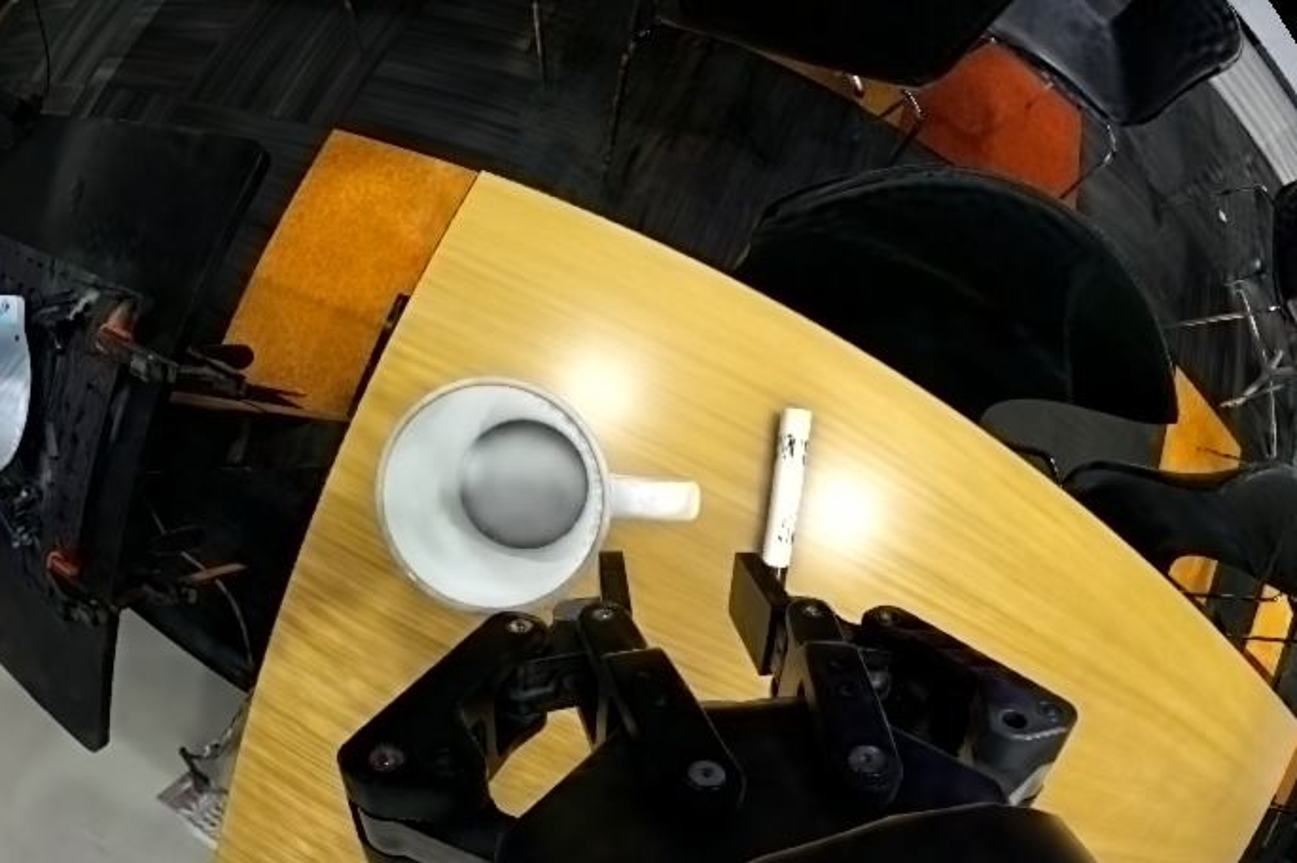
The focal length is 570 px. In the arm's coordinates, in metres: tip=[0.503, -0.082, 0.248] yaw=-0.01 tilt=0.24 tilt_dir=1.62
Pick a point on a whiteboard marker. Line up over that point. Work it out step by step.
Whiteboard marker: pixel (790, 466)
Going straight down, the gripper lands at: (633, 522)
Error right in the image ≈ 0.088 m
Error up in the image ≈ 0.036 m
Image right, in the arm's axes = (cos(yaw), sin(yaw)) = (cos(-0.01), sin(-0.01)) = (1.000, -0.010)
Image up, in the arm's axes = (-sin(yaw), cos(yaw)) = (0.010, 1.000)
Move = error right * image right + error up * image up = 0.088 * (1.000, -0.010) + 0.036 * (0.010, 1.000) = (0.088, 0.035) m
Goal = tip + move = (0.503, -0.082) + (0.088, 0.035) = (0.591, -0.047) m
Length of the move = sqrt(0.088^2 + 0.035^2) = 0.095 m
Already lined up (within 0.02 m)? 0.095 >= 0.02, so no
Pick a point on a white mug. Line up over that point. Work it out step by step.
White mug: pixel (451, 517)
Going straight down, the gripper lands at: (633, 522)
Error right in the image ≈ -0.099 m
Error up in the image ≈ 0.005 m
Image right, in the arm's axes = (cos(yaw), sin(yaw)) = (cos(-0.01), sin(-0.01)) = (1.000, -0.010)
Image up, in the arm's axes = (-sin(yaw), cos(yaw)) = (0.010, 1.000)
Move = error right * image right + error up * image up = -0.099 * (1.000, -0.010) + 0.005 * (0.010, 1.000) = (-0.099, 0.006) m
Goal = tip + move = (0.503, -0.082) + (-0.099, 0.006) = (0.404, -0.076) m
Length of the move = sqrt((-0.099)^2 + 0.006^2) = 0.099 m
Already lined up (within 0.02 m)? 0.099 >= 0.02, so no
